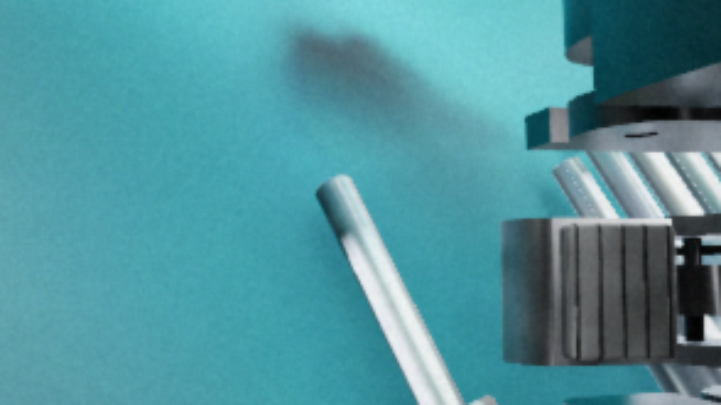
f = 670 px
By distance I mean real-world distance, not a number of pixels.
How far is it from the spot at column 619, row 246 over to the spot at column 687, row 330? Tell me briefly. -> 2.6 centimetres
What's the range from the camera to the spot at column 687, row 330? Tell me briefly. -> Estimated at 11.5 centimetres.
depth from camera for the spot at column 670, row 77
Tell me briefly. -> Depth: 4.6 centimetres.
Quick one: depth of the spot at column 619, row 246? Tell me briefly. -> Estimated at 10.3 centimetres.
